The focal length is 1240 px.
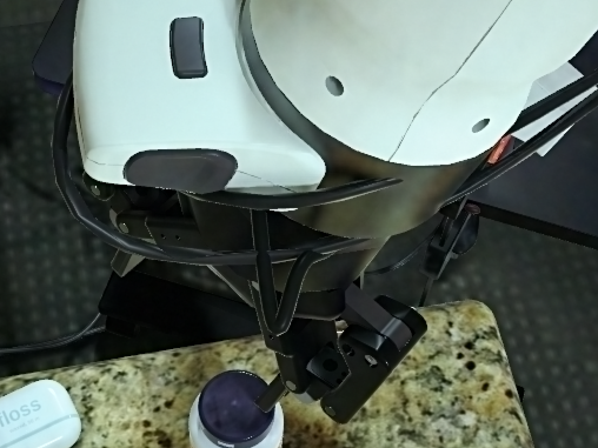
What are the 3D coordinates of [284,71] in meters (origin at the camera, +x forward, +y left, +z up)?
(0.341, 0.004, 0.042)

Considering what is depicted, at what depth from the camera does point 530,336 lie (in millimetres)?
1853

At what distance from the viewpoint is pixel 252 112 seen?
1.158ft

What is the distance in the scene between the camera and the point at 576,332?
1.861m

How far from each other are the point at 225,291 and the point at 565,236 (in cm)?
84.7

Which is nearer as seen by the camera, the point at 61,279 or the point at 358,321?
the point at 358,321

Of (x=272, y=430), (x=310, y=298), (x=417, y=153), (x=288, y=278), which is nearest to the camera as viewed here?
(x=417, y=153)

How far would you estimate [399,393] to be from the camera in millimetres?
761

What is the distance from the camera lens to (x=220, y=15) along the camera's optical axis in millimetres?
367

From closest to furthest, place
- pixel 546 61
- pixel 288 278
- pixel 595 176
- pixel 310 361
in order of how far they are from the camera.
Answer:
pixel 546 61 → pixel 288 278 → pixel 310 361 → pixel 595 176

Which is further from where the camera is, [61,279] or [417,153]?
[61,279]

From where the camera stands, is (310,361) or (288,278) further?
(310,361)

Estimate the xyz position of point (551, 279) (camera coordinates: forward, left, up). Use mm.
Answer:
(1902, -387, -85)

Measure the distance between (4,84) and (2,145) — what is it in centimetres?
11.8

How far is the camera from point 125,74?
35.7 centimetres

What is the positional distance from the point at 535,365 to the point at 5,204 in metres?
0.839

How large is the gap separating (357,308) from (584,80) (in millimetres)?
126

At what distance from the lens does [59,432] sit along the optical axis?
2.355 ft

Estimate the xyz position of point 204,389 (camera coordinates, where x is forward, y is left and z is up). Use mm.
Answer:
(645, 49, -86)

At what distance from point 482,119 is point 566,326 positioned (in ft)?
5.163

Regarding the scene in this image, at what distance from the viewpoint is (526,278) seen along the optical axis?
1901mm

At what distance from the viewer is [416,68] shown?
313 mm

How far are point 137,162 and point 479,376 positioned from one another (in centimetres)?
45.8
